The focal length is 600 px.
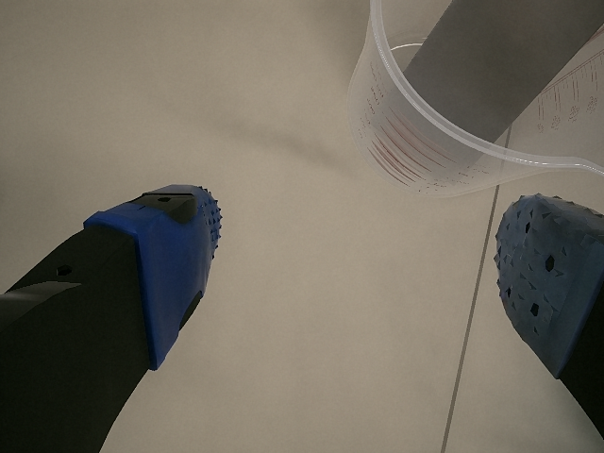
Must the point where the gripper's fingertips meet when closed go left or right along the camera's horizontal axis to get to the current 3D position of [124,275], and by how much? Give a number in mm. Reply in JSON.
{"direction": "left", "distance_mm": 37}

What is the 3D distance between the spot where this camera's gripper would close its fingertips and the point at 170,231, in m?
0.042

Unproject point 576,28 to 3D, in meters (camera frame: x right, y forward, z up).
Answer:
(0.089, 0.194, 0.064)

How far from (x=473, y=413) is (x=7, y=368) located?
20.8 centimetres

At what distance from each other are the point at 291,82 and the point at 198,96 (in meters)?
0.039

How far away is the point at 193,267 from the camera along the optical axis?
0.105 metres

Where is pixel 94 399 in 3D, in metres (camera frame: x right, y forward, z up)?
(-0.031, 0.088, -0.026)

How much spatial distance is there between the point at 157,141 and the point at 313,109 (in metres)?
0.065

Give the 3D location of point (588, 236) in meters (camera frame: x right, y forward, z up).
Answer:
(0.044, 0.091, -0.002)

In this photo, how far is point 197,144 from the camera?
0.241m

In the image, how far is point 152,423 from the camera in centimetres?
22.2

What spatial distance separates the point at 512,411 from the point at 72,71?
22.3 cm

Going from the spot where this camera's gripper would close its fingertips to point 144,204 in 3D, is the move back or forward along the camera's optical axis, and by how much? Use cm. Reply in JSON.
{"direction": "back", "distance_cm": 2.6}

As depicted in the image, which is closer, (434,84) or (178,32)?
(434,84)

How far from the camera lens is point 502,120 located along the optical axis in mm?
222

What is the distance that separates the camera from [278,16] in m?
0.254

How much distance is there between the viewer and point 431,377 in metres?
0.238

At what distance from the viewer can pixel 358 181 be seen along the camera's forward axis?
24.7 centimetres

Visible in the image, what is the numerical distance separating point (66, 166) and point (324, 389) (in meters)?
0.132

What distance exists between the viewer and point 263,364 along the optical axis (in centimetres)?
23.1

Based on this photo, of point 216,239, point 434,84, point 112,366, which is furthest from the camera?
point 434,84

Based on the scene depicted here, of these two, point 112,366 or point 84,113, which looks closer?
point 112,366

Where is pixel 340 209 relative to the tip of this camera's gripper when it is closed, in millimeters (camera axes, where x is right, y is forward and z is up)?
(5, 122, 0)

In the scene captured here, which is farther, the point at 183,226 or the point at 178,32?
the point at 178,32

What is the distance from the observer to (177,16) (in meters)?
0.248

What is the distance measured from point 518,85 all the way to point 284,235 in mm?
103

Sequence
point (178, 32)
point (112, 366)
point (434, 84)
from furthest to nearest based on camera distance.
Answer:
1. point (178, 32)
2. point (434, 84)
3. point (112, 366)
